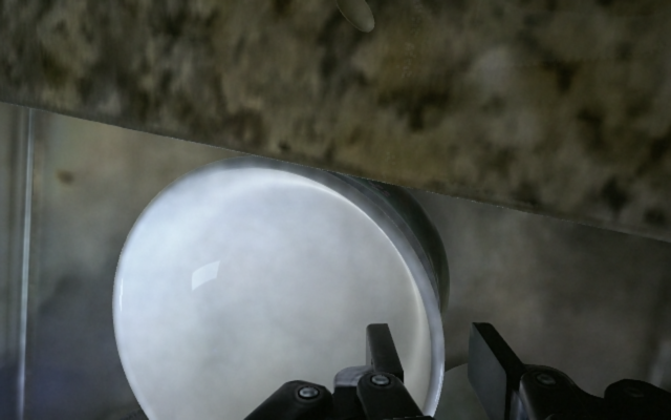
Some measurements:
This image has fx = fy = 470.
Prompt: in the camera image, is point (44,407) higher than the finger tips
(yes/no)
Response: No.

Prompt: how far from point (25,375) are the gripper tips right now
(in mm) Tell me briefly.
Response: Straight-line range from the fingertips to point (25,375): 350 millimeters.

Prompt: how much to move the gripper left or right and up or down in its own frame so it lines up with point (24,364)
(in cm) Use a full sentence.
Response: The alignment correction needed for point (24,364) in the tool frame is 27.1 centimeters left and 10.4 centimeters down.

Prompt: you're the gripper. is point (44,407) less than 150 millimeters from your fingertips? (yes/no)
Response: No

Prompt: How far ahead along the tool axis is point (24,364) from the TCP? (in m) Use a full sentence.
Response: The approach depth from the fingertips to point (24,364) is about 0.189 meters.

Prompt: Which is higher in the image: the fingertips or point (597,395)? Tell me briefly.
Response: The fingertips are higher in the image.

